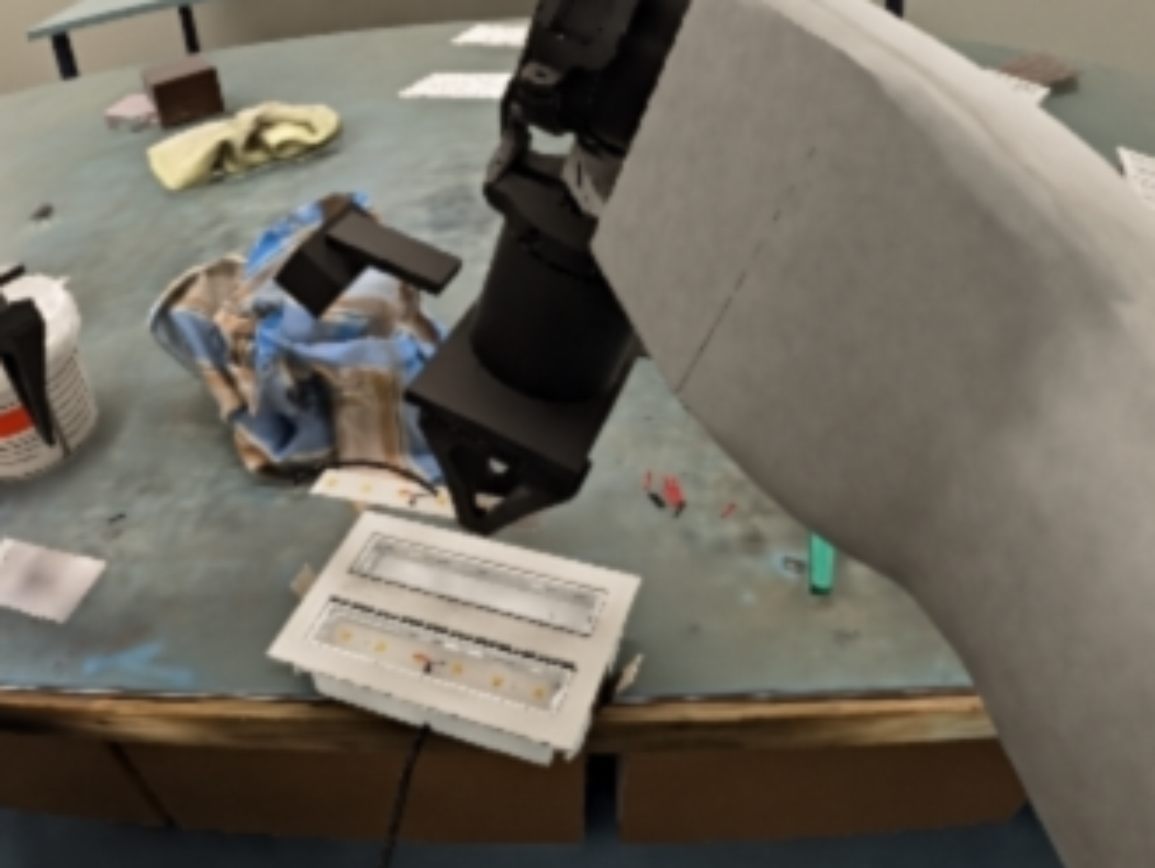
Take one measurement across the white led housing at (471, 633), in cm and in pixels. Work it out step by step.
True span ~ 17.7 cm
Opposite edges: (298, 580), (629, 682)
Span in the image = sqrt((629 - 298)**2 + (682 - 580)**2) = 346 px
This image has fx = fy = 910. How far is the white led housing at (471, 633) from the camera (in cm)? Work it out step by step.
Distance from the camera = focal length * true span / span in the image = 910 * 17.7 / 346 = 46.6 cm
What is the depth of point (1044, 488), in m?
0.122
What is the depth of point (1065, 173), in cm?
12.4
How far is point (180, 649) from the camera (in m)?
0.481
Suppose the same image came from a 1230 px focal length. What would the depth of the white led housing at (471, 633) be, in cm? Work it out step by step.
Distance from the camera = focal length * true span / span in the image = 1230 * 17.7 / 346 = 62.9 cm
